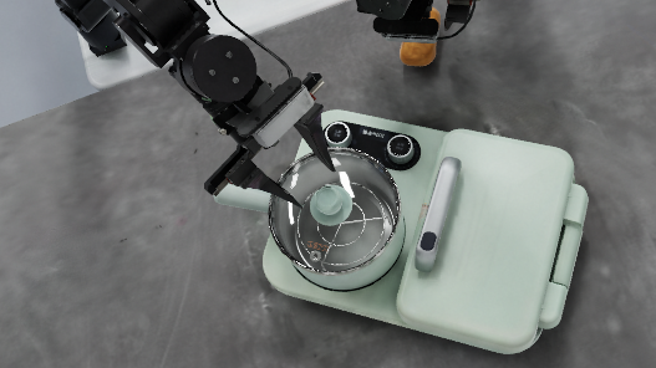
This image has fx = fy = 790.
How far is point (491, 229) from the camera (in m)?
0.940
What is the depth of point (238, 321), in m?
1.049
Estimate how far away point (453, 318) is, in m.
0.916
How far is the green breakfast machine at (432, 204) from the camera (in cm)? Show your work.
True size: about 25.2 cm
Opposite edges: (402, 325), (452, 130)
Size in pixels = sqrt((452 - 402)^2 + (325 - 130)^2) = 201 px
Distance from the camera = focal length * true size / size in pixels = 790 * 25.2 / 201 = 99.0 cm
